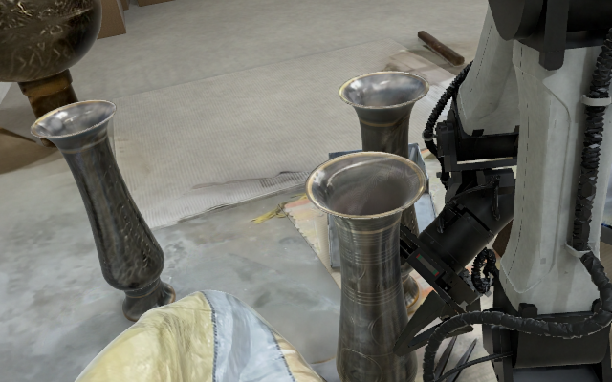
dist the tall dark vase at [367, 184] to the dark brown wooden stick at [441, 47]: 123 cm
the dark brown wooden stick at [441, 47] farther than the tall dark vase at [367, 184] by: 110 cm
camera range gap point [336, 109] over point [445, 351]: 67 cm
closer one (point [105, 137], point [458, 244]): point [458, 244]
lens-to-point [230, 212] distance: 104 cm
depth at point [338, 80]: 152 cm
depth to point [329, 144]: 121 cm
